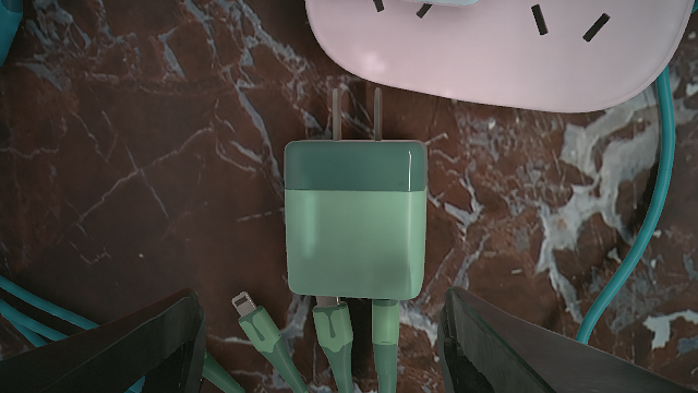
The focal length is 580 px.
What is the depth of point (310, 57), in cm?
19.0
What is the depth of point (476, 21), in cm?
14.9
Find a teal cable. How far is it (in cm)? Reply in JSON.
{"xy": [632, 262], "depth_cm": 17.3}
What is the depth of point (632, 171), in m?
0.18
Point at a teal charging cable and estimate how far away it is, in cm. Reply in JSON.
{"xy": [10, 312], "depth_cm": 22.3}
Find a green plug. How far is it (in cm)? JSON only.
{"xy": [348, 187], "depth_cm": 16.6}
